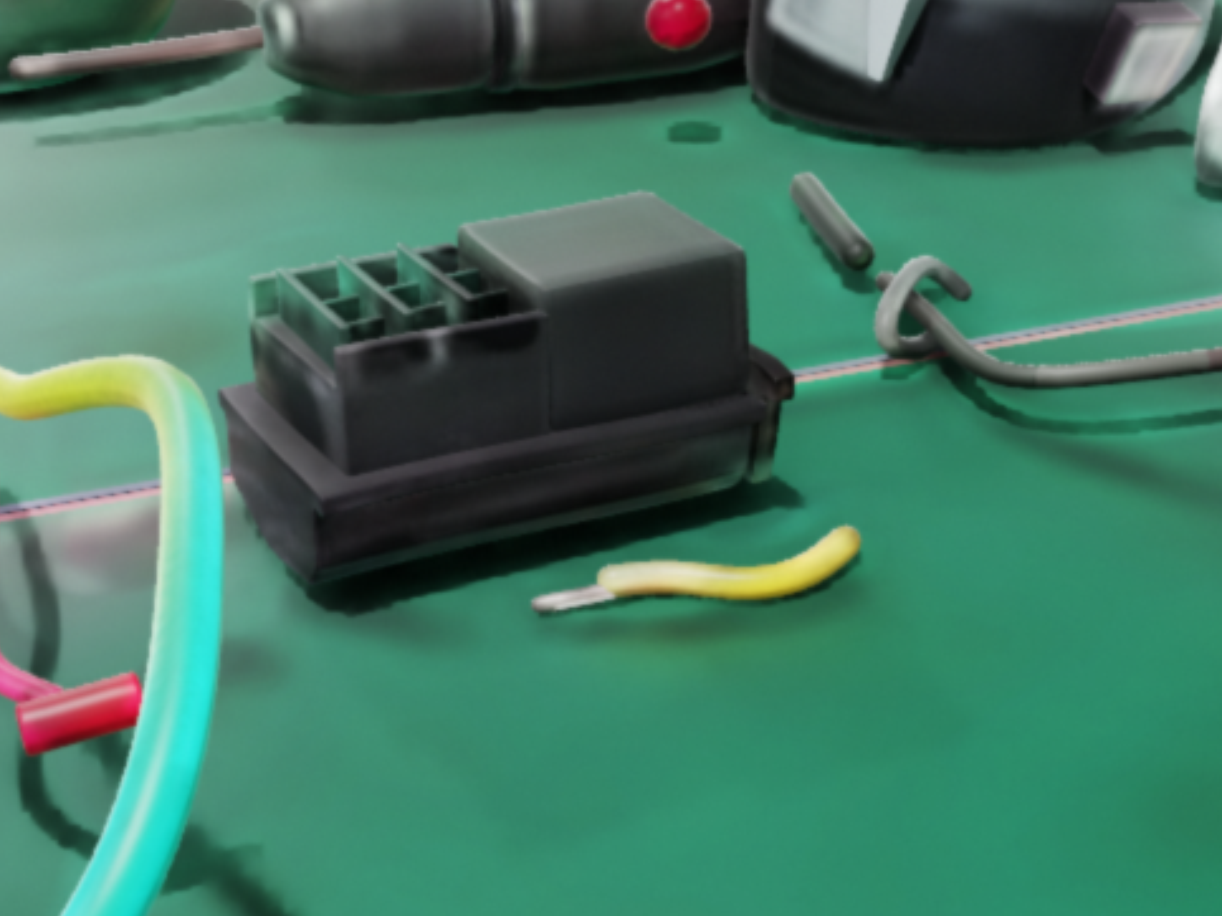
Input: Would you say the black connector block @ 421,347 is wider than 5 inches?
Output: Nope
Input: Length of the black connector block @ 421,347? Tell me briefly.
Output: Physically, the black connector block @ 421,347 is about 3.9 inches in length.
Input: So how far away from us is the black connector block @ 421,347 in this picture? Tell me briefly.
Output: The black connector block @ 421,347 has a depth from the camera of 13.0 inches.
